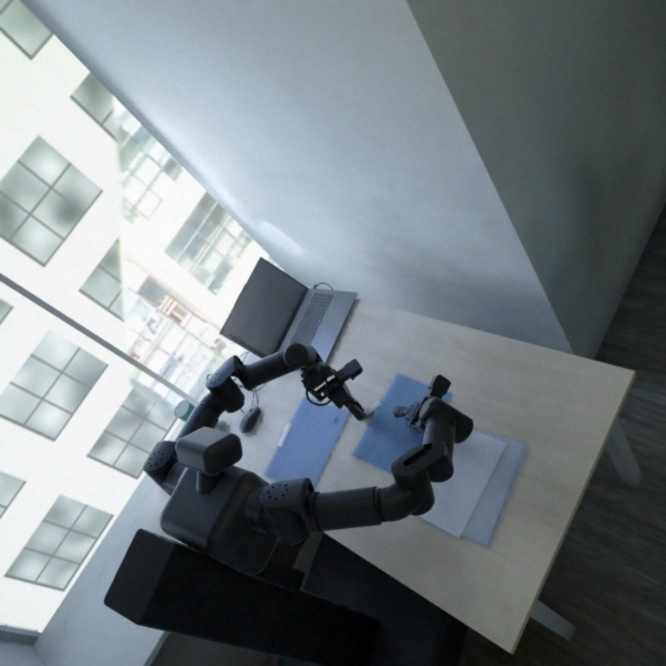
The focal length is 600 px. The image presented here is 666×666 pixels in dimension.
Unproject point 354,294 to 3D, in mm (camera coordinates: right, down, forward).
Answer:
(82, -150, 2326)

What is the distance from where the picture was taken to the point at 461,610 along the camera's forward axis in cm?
154.0

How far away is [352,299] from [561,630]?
52.21 inches

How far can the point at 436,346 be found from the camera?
79.21 inches

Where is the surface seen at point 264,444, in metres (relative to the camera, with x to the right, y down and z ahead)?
(-0.248, 0.406, 2.185)

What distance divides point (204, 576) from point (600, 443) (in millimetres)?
1058

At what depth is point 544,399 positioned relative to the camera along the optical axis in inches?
67.64

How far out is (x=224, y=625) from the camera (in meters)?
1.483

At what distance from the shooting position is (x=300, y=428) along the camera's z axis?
212.8 centimetres

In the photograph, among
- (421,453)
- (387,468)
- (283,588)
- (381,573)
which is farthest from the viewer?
(381,573)

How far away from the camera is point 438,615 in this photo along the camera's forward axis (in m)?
1.972

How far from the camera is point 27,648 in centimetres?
234.7

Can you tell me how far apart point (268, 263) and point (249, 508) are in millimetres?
1211

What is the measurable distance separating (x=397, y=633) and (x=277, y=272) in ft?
4.559

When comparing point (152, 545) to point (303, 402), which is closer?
point (152, 545)

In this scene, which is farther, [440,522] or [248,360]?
[248,360]

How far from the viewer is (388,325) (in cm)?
217.0
